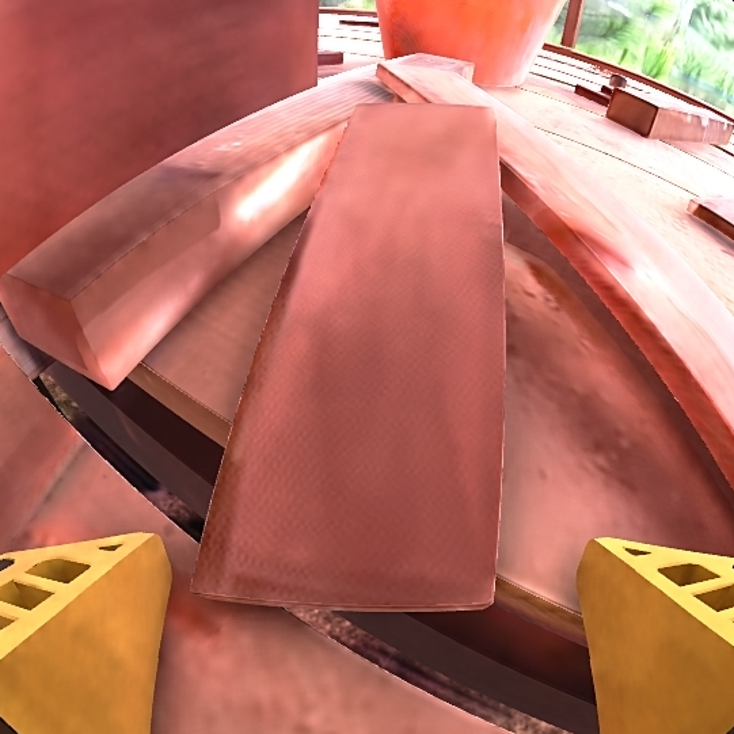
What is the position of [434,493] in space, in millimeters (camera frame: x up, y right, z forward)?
(-26, 14, 90)

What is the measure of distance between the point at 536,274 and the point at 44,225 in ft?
0.587

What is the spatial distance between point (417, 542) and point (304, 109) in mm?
223

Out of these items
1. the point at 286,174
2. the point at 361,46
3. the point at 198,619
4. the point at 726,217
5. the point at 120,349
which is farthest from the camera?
the point at 361,46

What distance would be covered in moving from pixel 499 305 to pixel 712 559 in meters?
0.081

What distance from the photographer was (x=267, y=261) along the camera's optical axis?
0.589 feet

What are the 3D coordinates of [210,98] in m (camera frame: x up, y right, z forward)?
(0.072, -0.043, 0.103)

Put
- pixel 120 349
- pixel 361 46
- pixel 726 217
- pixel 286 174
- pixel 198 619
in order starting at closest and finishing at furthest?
pixel 198 619 < pixel 120 349 < pixel 286 174 < pixel 726 217 < pixel 361 46

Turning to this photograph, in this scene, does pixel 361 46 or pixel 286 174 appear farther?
pixel 361 46

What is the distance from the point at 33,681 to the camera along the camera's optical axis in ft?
0.128

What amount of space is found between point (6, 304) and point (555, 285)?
0.718 ft

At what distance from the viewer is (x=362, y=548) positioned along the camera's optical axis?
0.085 meters

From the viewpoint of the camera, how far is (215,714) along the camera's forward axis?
0.073 m

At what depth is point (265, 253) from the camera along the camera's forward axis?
0.602 feet

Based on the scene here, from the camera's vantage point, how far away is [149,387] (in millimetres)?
150

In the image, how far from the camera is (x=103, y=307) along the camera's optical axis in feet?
0.376

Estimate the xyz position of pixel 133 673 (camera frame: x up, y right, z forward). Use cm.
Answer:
(-5.9, -4.7, 6.6)

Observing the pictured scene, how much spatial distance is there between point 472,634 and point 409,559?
0.416 ft

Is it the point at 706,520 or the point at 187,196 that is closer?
the point at 706,520

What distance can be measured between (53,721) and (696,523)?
6.31 inches

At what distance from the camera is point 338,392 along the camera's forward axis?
0.106 meters

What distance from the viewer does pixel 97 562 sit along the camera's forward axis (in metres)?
0.068

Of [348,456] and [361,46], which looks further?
[361,46]
